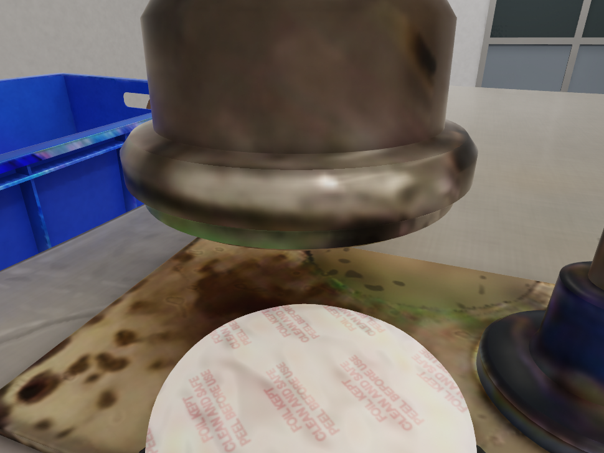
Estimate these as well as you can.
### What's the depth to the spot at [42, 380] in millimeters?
166 mm

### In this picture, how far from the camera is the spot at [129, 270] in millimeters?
257 mm

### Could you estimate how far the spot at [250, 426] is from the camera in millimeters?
74 mm

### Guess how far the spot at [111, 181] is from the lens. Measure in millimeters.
456 mm

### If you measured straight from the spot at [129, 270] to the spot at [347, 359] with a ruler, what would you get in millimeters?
207 mm

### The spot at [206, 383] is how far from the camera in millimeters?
83 mm

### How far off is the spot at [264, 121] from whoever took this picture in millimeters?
103 mm

